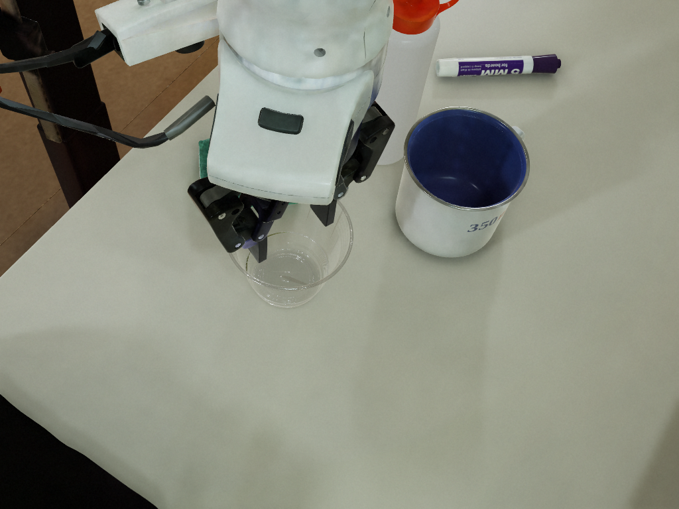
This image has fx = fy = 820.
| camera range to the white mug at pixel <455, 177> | 722 millimetres |
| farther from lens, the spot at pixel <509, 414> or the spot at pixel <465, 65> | the spot at pixel <465, 65> |
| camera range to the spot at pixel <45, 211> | 1550 millimetres |
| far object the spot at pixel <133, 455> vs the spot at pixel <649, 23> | the spot at pixel <649, 23> |
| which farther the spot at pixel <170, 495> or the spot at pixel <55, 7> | the spot at pixel <55, 7> |
